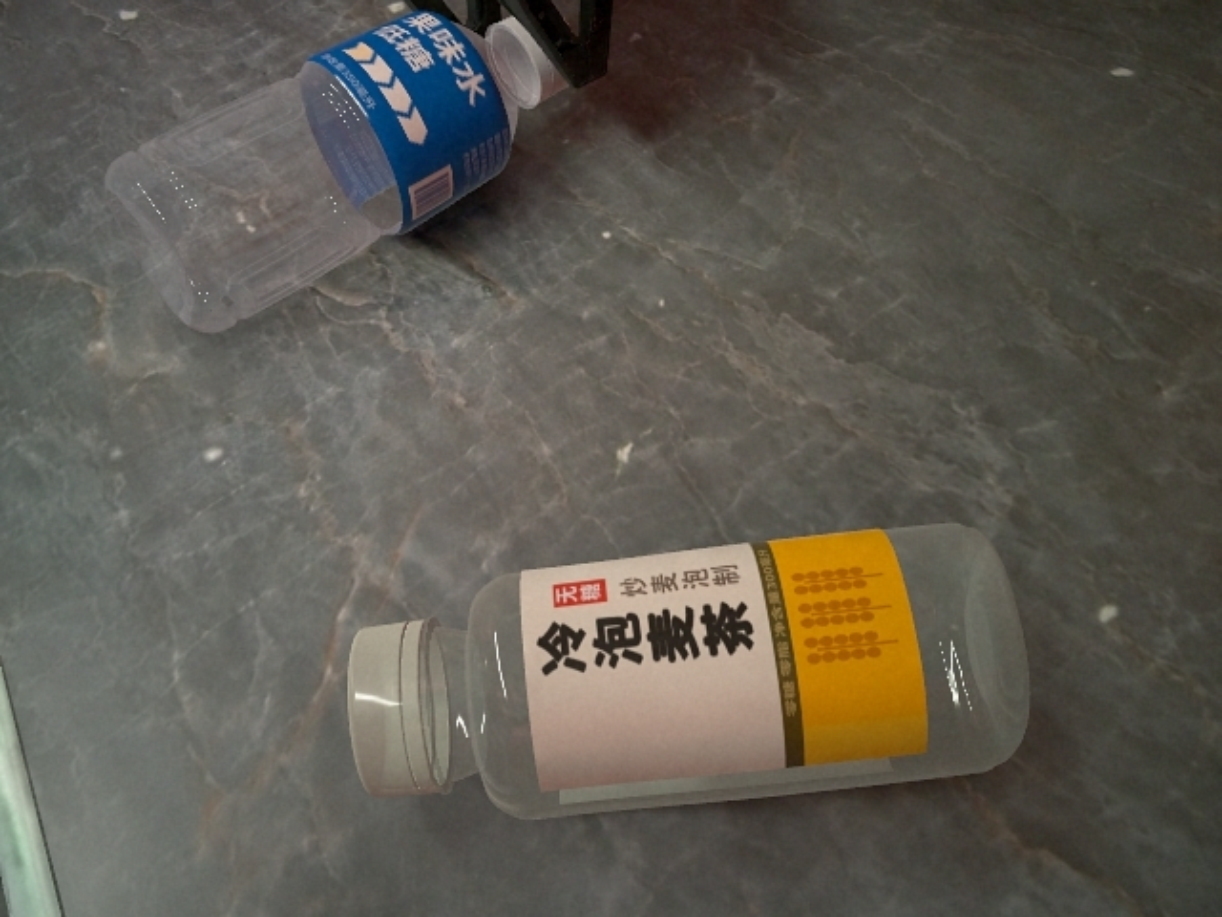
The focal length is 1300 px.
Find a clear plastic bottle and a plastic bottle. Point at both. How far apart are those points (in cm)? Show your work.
Clear plastic bottle: at (224, 230), depth ≈ 38.4 cm
Plastic bottle: at (800, 658), depth ≈ 27.4 cm
Difference across the image ≈ 19.0 cm
Depth difference = 38.4 - 27.4 = 11.0 cm
Straight-line distance = √(difference across the image² + depth difference²) = √(19.0² + 11.0²) = 22.0 cm
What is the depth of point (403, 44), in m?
0.410
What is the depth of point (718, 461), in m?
0.378
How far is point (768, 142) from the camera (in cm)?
46.4
